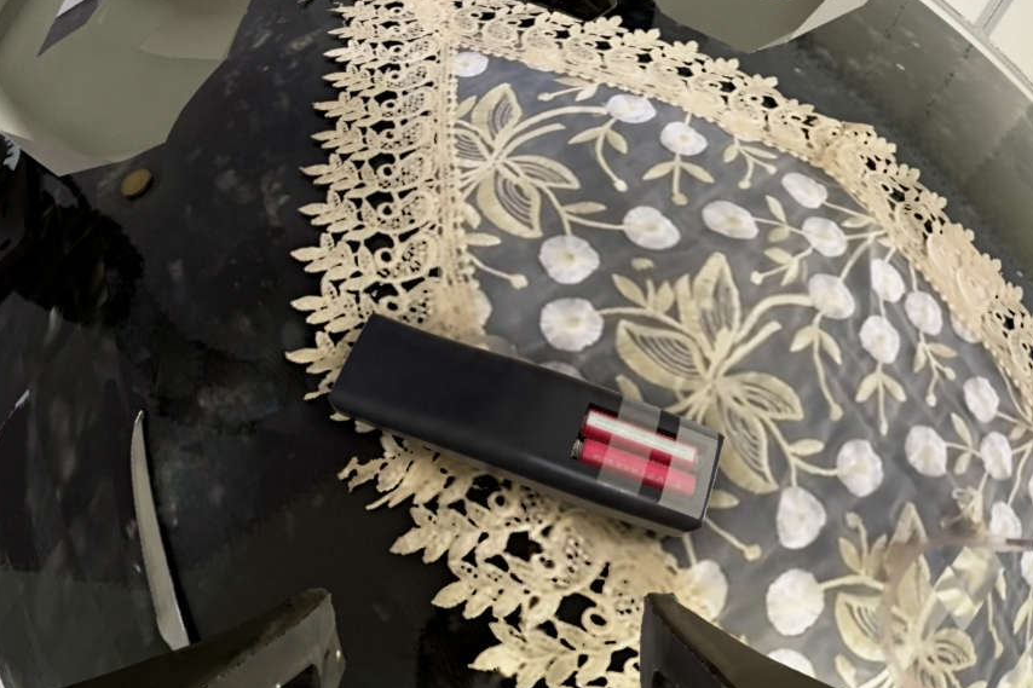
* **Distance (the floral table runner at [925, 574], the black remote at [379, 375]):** 25.5 cm
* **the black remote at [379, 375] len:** 14.6 cm
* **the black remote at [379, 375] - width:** 4.5 cm
